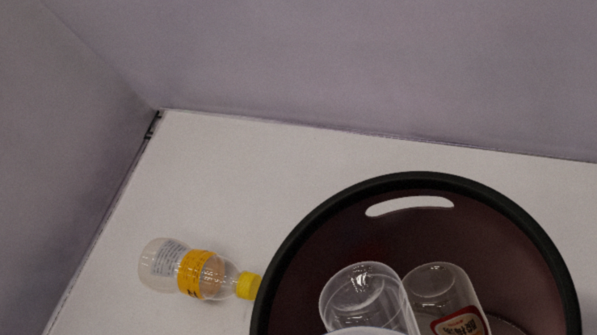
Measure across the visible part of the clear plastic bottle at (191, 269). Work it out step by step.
Actual span: about 5.5 cm
Opposite edges: (186, 295), (197, 248)
Span in the image = sqrt((197 - 186)^2 + (295 - 248)^2) = 48 px
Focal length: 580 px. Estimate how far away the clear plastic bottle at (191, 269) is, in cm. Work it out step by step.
Depth = focal length * actual span / span in the image = 580 * 5.5 / 48 = 66.5 cm
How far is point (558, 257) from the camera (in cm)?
32.1
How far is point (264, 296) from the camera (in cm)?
38.1
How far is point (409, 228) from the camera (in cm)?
44.2
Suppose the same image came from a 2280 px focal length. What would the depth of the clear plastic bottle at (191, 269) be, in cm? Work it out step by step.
Depth = focal length * actual span / span in the image = 2280 * 5.5 / 48 = 261.2 cm
